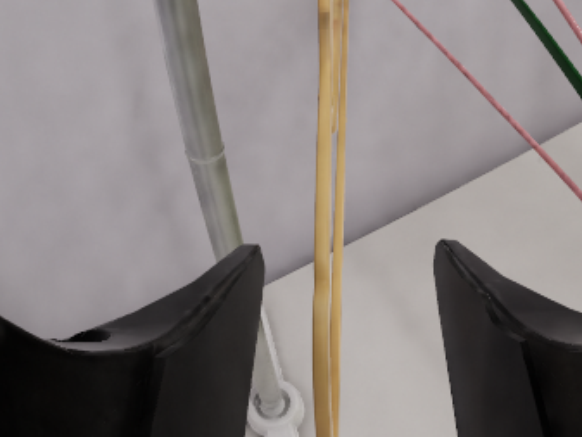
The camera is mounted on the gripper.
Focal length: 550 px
the spot at column 266, row 197 depth (from camera) (cm)	62.2
the spot at column 565, row 202 z-depth (cm)	69.0
greater camera distance (the spot at column 228, row 88, the spot at column 385, row 304)	spot at column 385, row 304
the spot at column 294, row 199 observed depth (cm)	64.5
the spot at column 296, row 185 depth (cm)	63.2
the spot at column 455, row 18 depth estimate (cm)	57.4
